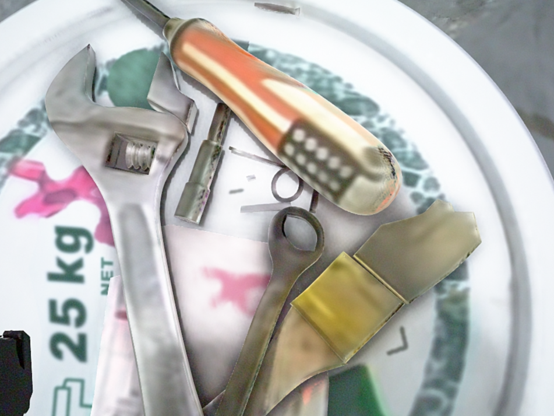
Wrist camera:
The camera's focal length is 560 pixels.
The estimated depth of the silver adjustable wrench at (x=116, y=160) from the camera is 25.3cm.
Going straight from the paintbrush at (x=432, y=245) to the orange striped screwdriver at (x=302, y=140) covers 7.0cm.
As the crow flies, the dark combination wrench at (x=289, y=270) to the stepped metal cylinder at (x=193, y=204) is 5.0cm.
